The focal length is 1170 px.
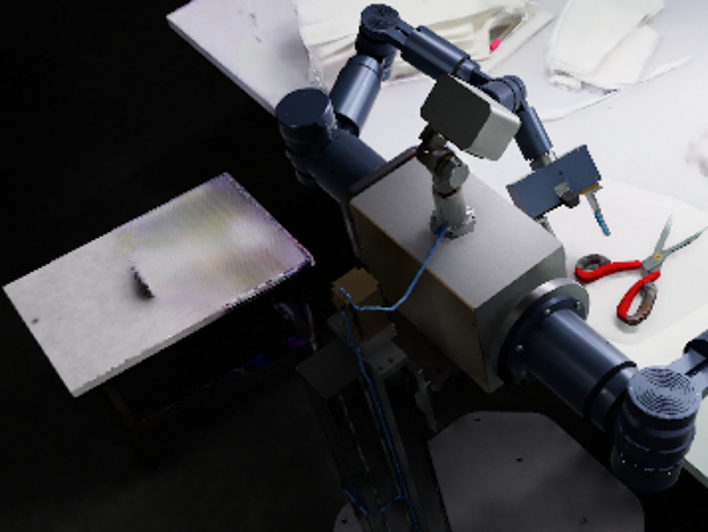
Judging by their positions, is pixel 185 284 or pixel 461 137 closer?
pixel 461 137

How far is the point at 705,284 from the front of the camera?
83.10 inches

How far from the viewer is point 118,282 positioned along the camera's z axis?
9.603 feet

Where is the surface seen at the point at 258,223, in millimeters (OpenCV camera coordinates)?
(-238, -106, 2966)

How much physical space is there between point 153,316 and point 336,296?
1.28 meters

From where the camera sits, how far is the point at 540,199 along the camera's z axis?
2109 mm

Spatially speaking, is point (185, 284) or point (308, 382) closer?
point (308, 382)

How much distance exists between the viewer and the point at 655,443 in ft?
4.80

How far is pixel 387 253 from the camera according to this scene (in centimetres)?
173.8

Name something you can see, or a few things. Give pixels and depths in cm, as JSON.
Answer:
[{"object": "red handled scissors", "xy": [588, 265], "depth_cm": 217.9}, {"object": "small rectangular table", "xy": [159, 257], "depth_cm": 295.7}]

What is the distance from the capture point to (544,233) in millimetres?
1637

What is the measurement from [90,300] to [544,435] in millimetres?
1170

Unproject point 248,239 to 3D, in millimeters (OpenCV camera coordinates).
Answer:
(-261, -66, 2937)

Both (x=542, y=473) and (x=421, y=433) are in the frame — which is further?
(x=542, y=473)

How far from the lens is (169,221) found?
303.3cm

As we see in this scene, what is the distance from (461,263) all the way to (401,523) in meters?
0.58

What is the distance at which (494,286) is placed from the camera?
159.2cm

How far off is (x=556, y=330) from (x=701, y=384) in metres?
0.21
